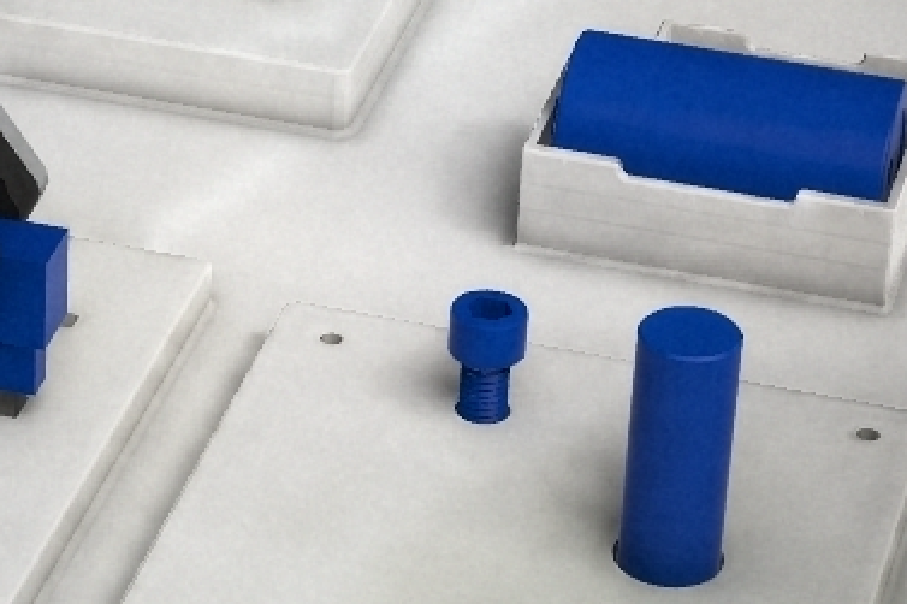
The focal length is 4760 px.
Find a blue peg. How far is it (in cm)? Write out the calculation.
Location: (682, 369)
Opposite edges: (665, 586), (693, 305)
Size in the image = √((693 − 665)² + (586 − 305)²) = 282 px
True size ≈ 4.4 cm
Depth = focal length × true size ÷ size in the image = 4760 × 4.4 ÷ 282 = 74.3 cm
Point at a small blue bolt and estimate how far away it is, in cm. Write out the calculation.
Location: (479, 340)
Opposite edges: (480, 422), (491, 289)
Size in the image = √((491 − 480)² + (422 − 289)²) = 133 px
True size ≈ 2.2 cm
Depth = focal length × true size ÷ size in the image = 4760 × 2.2 ÷ 133 = 78.7 cm
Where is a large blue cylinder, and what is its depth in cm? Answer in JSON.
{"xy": [689, 99], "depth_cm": 82.8}
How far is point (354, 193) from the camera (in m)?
0.86
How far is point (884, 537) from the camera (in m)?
0.75
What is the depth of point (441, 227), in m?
0.85
